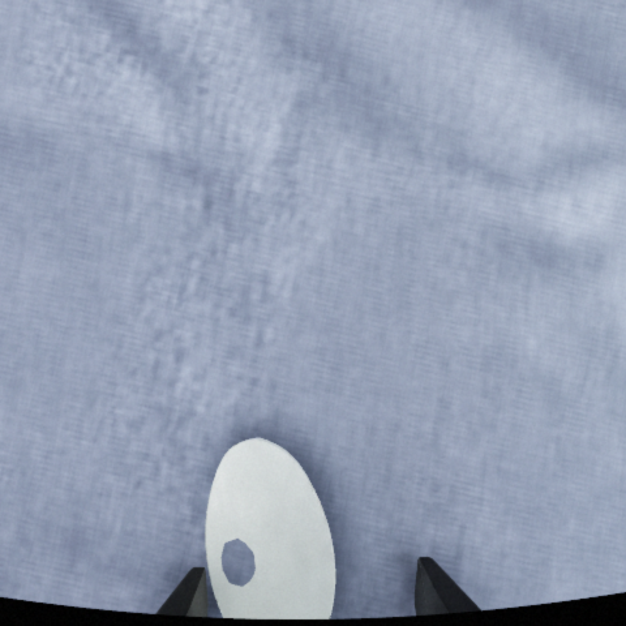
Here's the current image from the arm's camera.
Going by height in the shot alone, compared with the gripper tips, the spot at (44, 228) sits higher.
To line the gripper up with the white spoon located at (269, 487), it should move 0 inches left and 1 inch up.
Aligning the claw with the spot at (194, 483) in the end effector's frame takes 1 inch left and 1 inch up.
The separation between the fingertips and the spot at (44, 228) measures 4 inches.
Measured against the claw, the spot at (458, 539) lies right.
